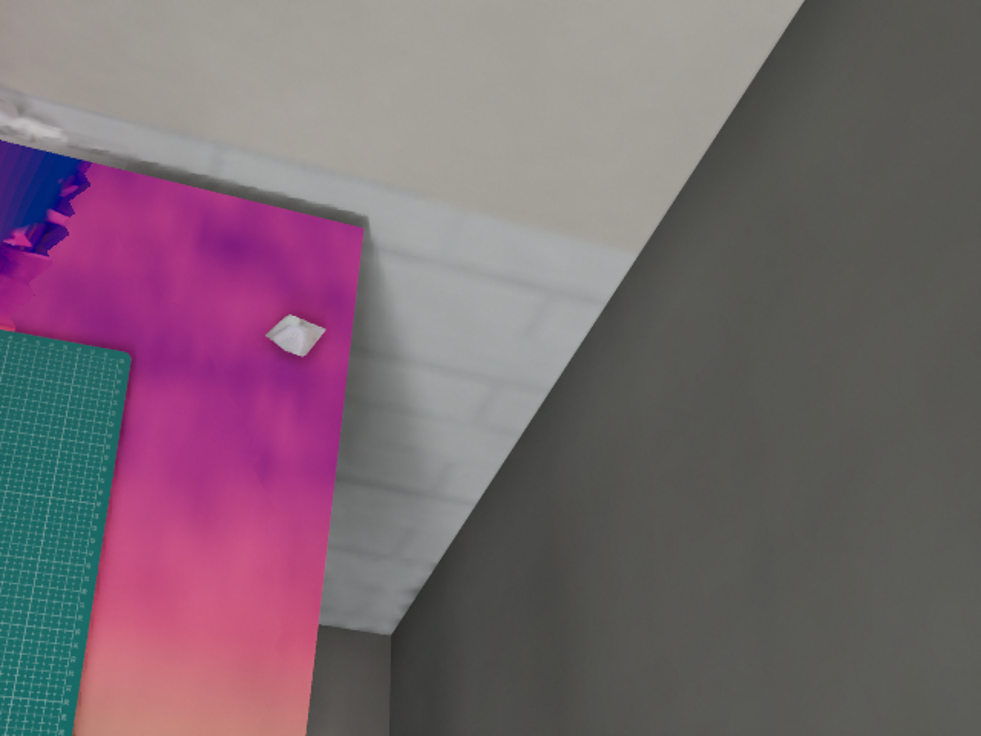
gripper aperture needed for the folded white paper at (302, 339) (cm)? Reply in plain English.

About 3.4cm, judging by the image.

Give me the range from the camera to the folded white paper at (302, 339). I need it in cm. Reply in plain English.

Close to 106.7cm.

